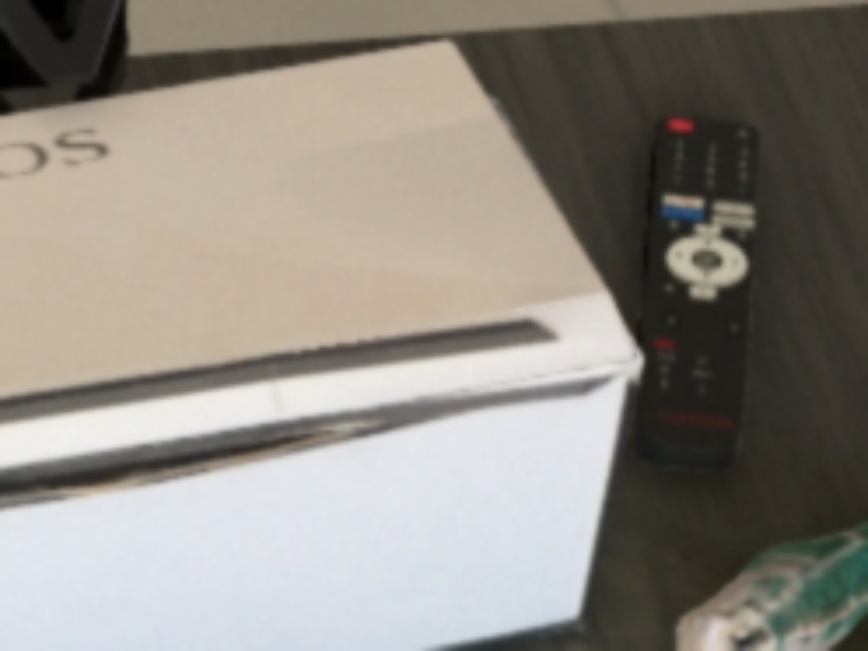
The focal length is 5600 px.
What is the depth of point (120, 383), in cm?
166.9
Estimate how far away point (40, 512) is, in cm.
167.1
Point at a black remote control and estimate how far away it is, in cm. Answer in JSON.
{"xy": [698, 190], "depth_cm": 193.6}
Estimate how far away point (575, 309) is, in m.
1.700
